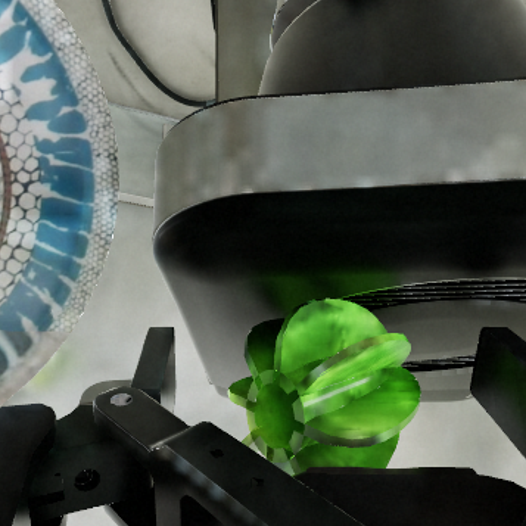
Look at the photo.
- how far forward must the claw go to be level with the black power cord
Use centimeters.
- 36.4 cm more.
- Report the horizontal and vertical correction that brings the gripper in line with the black power cord. Use centimeters.
- I'd say 12.0 cm left and 13.6 cm up.
- Is the spot at pixel column 0, row 89 left or right of the robot hand?
- Hmm, left.
- By how much, and which way, is the spot at pixel column 0, row 279 off to the side of the gripper (centimeters)?
- 20.2 cm left, more or less.
- Would a 60 cm advance of the TCP along its approach vector fall short of the spot at pixel column 0, row 279?
- No
- If the hand keeps moving straight where it points, how far until the fingertips are level with the spot at pixel column 0, row 89 (centimeters)?
- 29.2 cm more.
- On the wrist camera, does the arm need to shift up or down to be pointed dead at the spot at pixel column 0, row 89?
- I'd say up.
